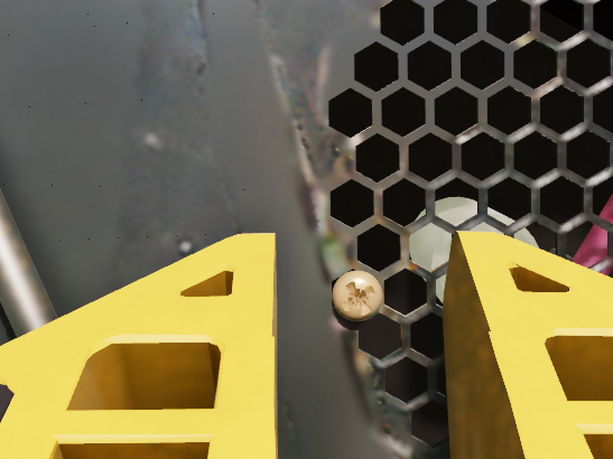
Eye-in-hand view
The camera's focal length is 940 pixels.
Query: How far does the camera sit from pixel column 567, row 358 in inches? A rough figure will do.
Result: 3 inches.
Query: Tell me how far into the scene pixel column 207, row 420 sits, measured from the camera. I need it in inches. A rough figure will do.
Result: The camera is 3 inches from pixel column 207, row 420.
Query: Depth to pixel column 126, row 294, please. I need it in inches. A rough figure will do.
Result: About 3 inches from the camera.
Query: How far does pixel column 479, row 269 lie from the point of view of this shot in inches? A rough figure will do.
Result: Around 3 inches.
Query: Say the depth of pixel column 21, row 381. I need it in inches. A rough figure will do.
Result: Roughly 3 inches from the viewpoint.
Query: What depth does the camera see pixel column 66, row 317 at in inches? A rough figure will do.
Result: It's roughly 3 inches from the lens.
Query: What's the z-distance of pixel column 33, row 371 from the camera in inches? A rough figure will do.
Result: I'd estimate 3 inches.
